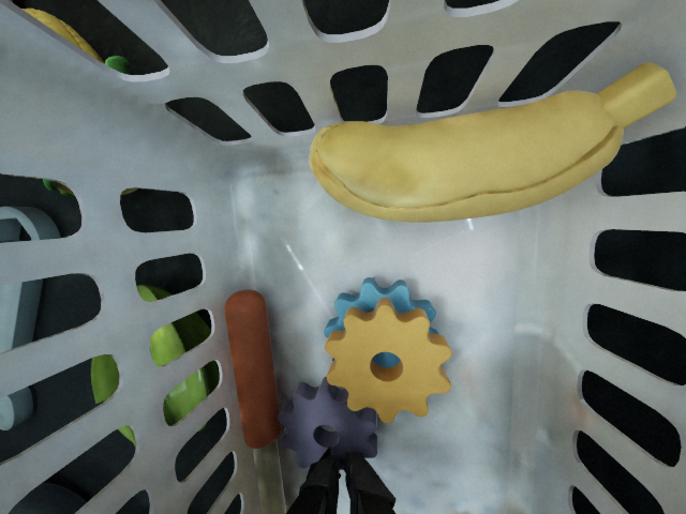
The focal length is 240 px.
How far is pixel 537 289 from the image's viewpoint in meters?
0.102

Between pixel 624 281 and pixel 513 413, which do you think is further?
pixel 513 413

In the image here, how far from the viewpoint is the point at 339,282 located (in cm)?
11.6

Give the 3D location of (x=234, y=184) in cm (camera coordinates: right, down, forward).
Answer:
(-5.3, -3.5, 11.7)

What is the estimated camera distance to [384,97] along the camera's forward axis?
10.6 cm

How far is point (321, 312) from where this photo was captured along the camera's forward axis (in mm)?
120

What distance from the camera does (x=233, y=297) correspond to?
0.110 m

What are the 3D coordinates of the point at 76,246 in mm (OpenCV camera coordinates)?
(-74, -3, 67)

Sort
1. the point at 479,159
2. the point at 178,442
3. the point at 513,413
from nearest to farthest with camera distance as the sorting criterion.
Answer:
the point at 479,159
the point at 178,442
the point at 513,413

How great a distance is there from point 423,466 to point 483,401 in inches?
1.92

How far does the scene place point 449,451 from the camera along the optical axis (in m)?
0.122

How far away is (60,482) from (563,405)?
339 millimetres

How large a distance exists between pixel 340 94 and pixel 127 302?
0.116 m

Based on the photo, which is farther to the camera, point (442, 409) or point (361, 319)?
point (442, 409)

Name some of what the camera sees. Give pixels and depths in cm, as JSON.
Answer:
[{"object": "light blue toy gear", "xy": [401, 298], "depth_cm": 10.3}, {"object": "yellow flower shaped toy", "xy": [416, 352], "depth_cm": 9.5}, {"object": "toy banana", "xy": [505, 162], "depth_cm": 6.7}]

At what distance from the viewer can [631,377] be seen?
0.072 meters

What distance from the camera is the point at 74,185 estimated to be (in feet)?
0.218

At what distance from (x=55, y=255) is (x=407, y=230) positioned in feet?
0.374
